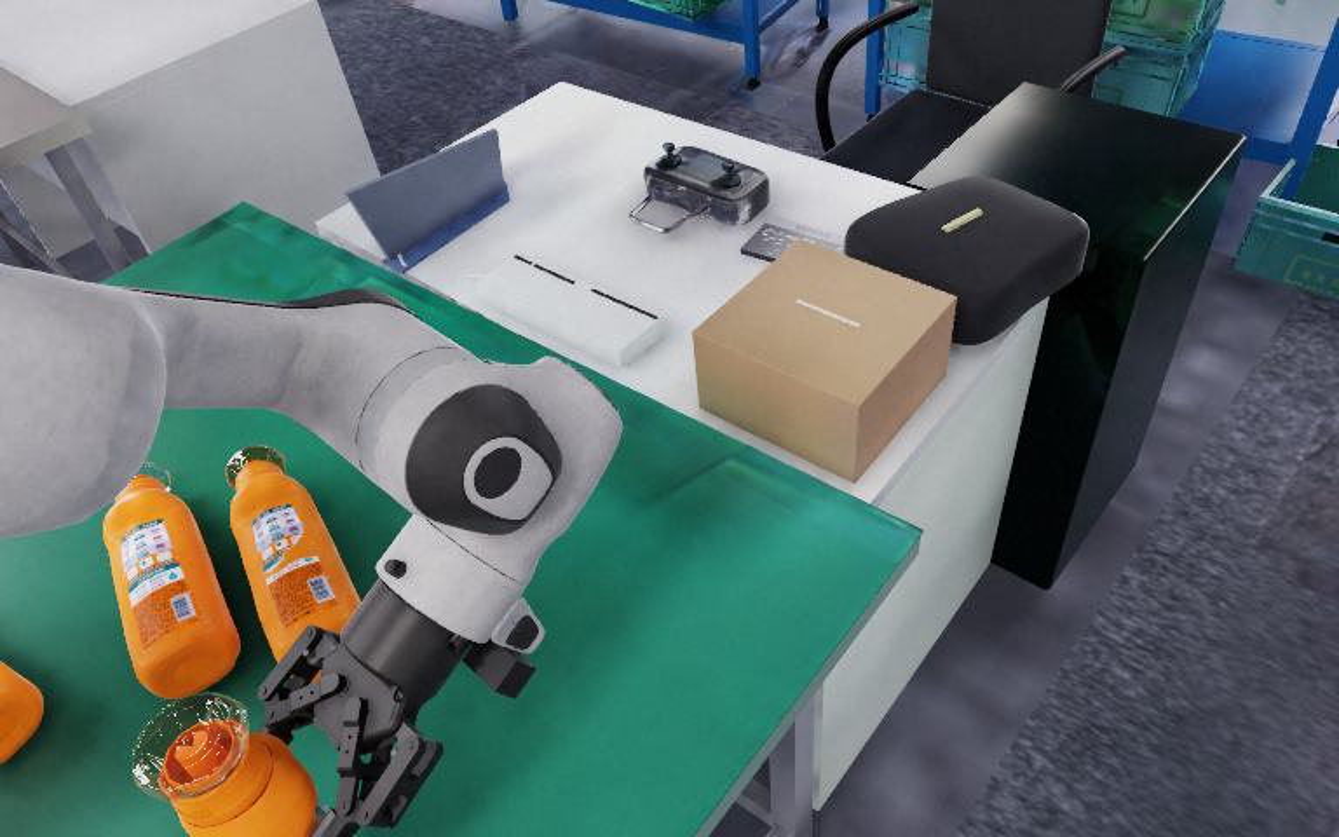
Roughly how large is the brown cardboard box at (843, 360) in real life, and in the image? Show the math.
Real size ~ 25.1 cm
Opposite edges: (725, 302), (925, 400)
Size in the image = sqrt((925 - 725)**2 + (400 - 302)**2) = 223 px
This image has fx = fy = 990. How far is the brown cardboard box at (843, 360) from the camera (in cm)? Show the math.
Distance = focal length * real size / size in the image = 990 * 25.1 / 223 = 111.4 cm
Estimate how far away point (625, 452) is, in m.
1.103
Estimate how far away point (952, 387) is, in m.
1.154
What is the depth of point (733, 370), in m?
1.079
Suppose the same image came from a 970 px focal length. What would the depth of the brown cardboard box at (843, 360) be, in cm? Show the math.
Distance = focal length * real size / size in the image = 970 * 25.1 / 223 = 109.2 cm
